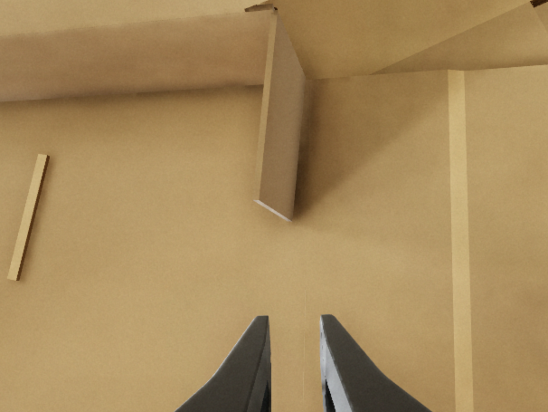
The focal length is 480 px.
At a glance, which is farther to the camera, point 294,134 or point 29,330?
point 29,330

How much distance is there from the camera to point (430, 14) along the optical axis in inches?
6.93

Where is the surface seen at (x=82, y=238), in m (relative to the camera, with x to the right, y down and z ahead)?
(-0.074, 0.013, 0.190)

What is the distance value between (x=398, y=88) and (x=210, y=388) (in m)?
0.130

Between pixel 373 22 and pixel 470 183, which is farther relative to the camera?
pixel 373 22

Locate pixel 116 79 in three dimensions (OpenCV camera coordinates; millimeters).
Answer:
(-58, -47, 184)

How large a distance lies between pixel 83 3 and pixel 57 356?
124mm

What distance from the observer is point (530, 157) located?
0.510 feet

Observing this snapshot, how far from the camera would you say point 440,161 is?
162mm

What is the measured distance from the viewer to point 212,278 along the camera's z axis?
6.86 inches

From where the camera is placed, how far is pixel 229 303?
171 millimetres

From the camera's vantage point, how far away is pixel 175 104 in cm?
19.1

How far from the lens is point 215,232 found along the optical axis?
0.177 meters

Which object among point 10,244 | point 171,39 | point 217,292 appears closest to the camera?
point 171,39

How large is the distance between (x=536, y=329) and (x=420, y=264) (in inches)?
1.56

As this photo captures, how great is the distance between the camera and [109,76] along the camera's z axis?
0.596 ft

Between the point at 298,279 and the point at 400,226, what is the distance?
0.128 feet
